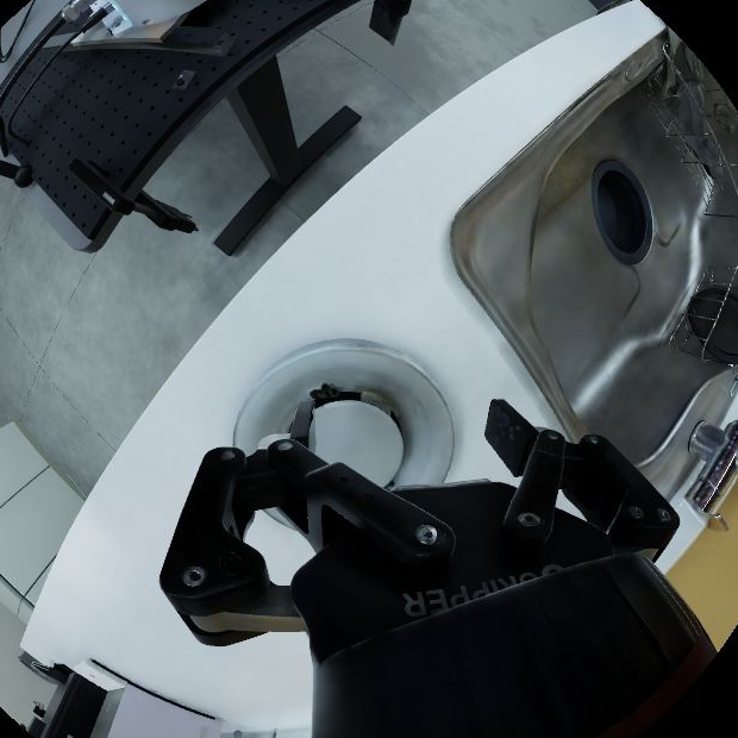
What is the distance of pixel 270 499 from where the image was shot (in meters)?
0.100

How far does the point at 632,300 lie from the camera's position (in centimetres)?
43.5

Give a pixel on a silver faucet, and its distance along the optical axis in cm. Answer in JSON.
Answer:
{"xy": [700, 443], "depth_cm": 27.5}

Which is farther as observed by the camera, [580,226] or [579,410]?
[579,410]

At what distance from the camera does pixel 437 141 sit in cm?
17.2

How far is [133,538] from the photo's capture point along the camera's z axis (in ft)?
0.725

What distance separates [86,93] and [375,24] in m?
0.442

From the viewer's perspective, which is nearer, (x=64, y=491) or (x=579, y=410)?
(x=579, y=410)

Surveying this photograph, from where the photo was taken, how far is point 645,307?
0.442m

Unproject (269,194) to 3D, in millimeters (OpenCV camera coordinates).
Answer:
(-288, -527, 860)

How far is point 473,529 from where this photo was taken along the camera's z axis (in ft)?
0.245

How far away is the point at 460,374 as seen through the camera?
214 mm

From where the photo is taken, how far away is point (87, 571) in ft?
0.754

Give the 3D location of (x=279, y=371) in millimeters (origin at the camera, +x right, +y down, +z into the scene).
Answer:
(-51, 2, 180)

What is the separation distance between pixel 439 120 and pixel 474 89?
44mm

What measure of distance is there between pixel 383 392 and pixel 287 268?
0.315ft

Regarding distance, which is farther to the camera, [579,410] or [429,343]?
[579,410]

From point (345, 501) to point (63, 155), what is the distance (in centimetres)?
48.7
